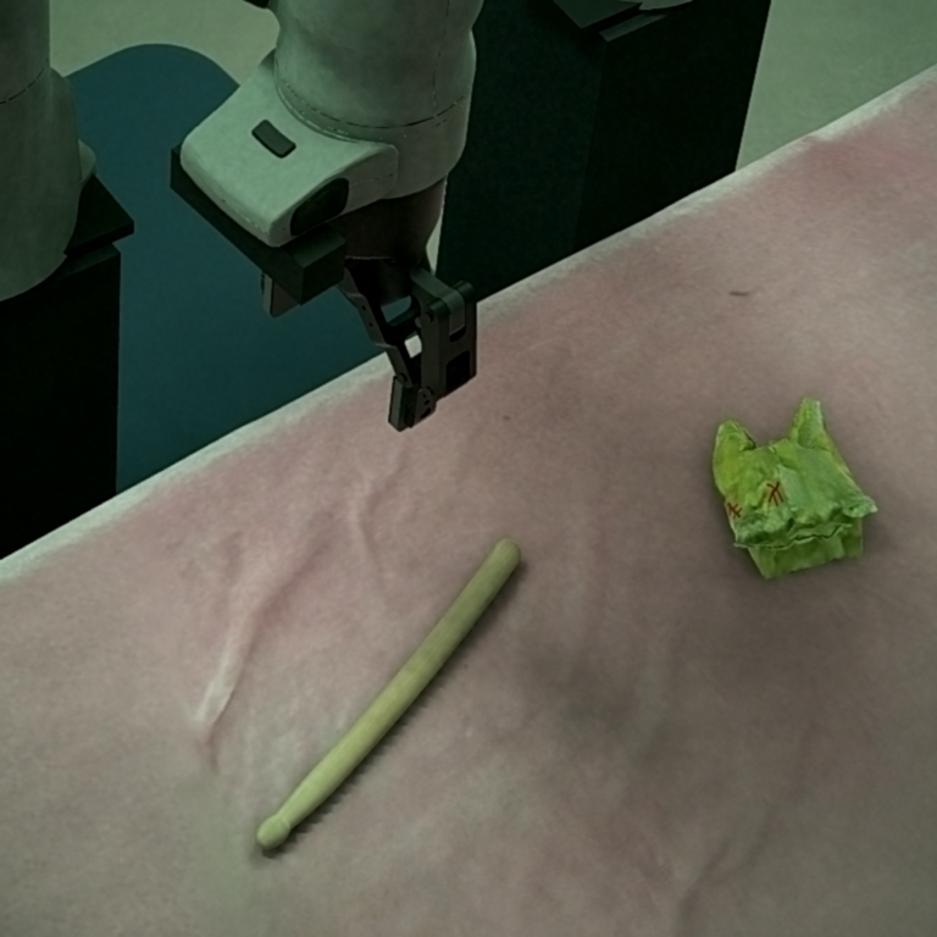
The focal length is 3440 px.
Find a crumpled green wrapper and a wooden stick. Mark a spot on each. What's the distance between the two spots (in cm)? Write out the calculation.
Crumpled green wrapper: at (763, 493), depth ≈ 190.6 cm
Wooden stick: at (420, 664), depth ≈ 182.6 cm
Gap across the image ≈ 20.9 cm
Depth gap = 190.6 - 182.6 = 8.0 cm
Distance = √(gap across the image² + depth gap²) = √(20.9² + 8.0²) = 22.4 cm
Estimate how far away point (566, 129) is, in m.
2.262
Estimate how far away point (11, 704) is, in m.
1.804
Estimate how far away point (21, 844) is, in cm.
174.9
